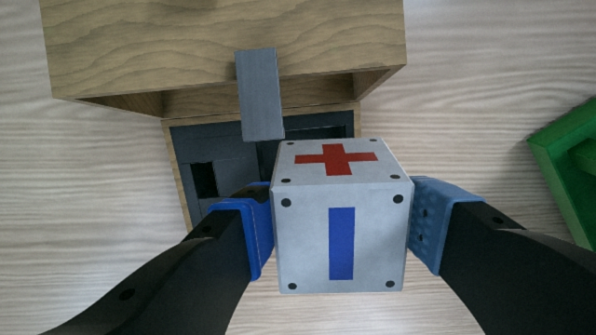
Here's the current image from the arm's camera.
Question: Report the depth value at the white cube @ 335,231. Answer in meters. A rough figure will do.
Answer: ~0.11 m.

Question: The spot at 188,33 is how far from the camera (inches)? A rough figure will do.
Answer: ~4 in.

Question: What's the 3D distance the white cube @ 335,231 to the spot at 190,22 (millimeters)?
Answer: ~82 mm.

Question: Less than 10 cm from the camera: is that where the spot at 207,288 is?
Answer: Yes.

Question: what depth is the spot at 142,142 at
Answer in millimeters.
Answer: ~208 mm.

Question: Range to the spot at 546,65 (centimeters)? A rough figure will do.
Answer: ~20 cm.

